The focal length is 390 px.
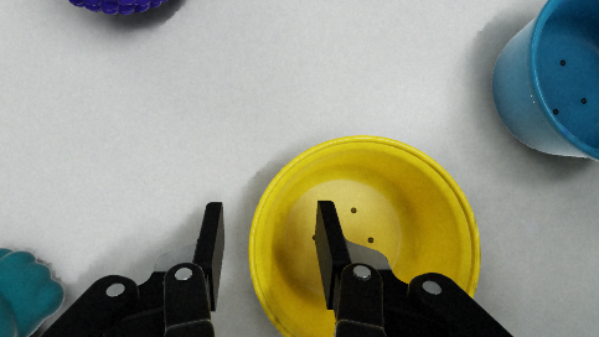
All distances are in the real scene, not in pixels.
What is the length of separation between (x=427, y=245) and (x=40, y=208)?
0.590 ft

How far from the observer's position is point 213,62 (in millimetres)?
189

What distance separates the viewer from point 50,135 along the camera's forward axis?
17.9cm

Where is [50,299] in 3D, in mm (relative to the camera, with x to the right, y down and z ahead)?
(-108, 57, 162)

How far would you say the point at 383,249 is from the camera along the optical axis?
7.57 inches

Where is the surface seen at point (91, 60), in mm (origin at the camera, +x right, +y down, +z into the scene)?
(-102, -53, 183)

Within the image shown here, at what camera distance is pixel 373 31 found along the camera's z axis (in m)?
0.198

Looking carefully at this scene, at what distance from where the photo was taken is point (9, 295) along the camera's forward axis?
0.149m

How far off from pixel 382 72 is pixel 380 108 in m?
0.018

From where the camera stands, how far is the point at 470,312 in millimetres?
108

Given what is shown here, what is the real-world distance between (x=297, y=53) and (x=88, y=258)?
14.0cm

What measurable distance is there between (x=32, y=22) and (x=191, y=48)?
7.9 centimetres

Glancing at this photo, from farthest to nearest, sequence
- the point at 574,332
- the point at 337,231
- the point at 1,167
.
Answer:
the point at 574,332, the point at 1,167, the point at 337,231

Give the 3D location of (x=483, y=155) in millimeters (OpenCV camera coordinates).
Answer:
(89, -7, 201)

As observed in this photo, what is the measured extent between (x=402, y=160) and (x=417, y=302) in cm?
6.2

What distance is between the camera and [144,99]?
0.185 metres

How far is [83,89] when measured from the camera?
182 millimetres

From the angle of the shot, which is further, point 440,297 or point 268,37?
point 268,37

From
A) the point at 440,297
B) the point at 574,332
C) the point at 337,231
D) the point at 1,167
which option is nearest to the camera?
the point at 440,297

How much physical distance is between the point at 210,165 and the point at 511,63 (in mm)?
144

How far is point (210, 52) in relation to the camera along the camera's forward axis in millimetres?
189

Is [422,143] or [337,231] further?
[422,143]

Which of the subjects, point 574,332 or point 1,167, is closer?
point 1,167
